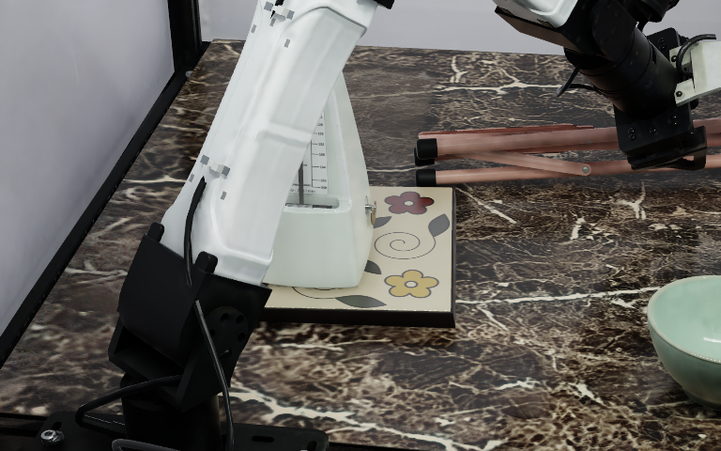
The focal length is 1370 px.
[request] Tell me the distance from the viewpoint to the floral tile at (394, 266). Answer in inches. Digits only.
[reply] 44.1
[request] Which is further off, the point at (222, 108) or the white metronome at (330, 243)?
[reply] white metronome at (330, 243)
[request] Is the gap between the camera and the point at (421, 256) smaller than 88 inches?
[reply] Yes
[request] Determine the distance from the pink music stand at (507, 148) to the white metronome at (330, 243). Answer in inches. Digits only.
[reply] 9.6
